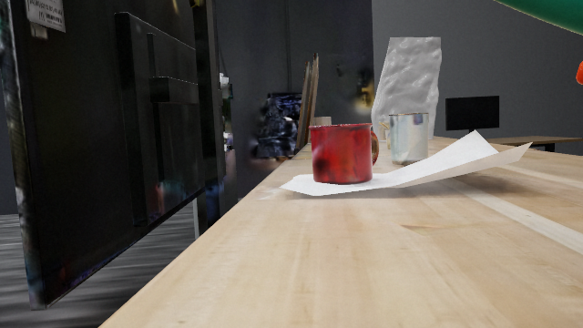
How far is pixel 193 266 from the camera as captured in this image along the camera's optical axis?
0.262 metres

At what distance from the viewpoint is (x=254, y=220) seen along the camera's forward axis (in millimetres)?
381

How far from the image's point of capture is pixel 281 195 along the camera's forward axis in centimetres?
51.3

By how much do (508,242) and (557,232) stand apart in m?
0.048

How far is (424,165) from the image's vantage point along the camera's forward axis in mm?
631

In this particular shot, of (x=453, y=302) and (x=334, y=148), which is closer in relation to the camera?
(x=453, y=302)

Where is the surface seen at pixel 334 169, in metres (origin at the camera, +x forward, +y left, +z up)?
(0.548, -0.057, -0.008)

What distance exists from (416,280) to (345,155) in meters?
0.329

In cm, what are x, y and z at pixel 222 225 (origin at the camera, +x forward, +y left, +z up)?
(36.9, 6.1, -5.5)

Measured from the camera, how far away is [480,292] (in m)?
0.203

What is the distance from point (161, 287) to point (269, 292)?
6.2 cm

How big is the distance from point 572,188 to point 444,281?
343 mm

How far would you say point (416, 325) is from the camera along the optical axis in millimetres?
173

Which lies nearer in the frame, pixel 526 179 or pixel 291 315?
pixel 291 315

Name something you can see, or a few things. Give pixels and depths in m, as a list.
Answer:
- red mug (346, 157): 0.544 m
- white paper (458, 162): 0.593 m

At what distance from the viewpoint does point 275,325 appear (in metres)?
0.179

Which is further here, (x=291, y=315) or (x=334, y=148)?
(x=334, y=148)

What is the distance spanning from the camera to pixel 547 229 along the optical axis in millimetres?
307
